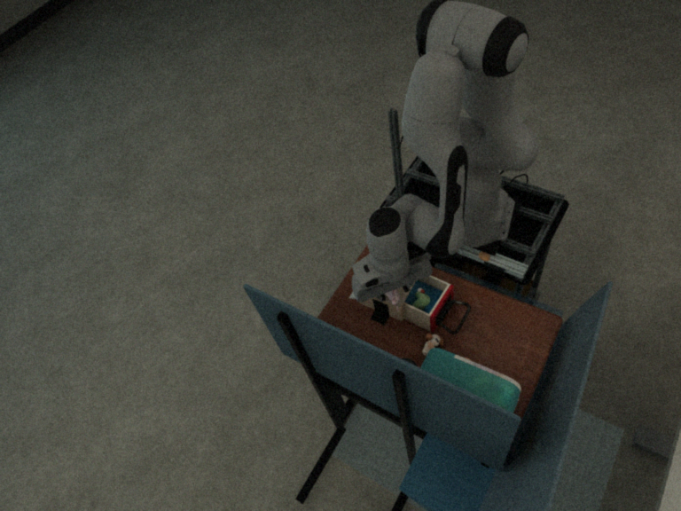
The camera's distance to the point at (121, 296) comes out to 2.4 m.
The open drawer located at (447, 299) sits 1.3 m from the camera.
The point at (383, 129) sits 2.8 m from the camera.
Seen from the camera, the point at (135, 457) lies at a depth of 2.0 m.
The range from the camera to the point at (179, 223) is 2.7 m.
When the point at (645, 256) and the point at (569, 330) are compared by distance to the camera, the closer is the point at (569, 330).
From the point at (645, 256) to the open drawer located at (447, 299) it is 1.3 m.
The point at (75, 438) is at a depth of 2.1 m.
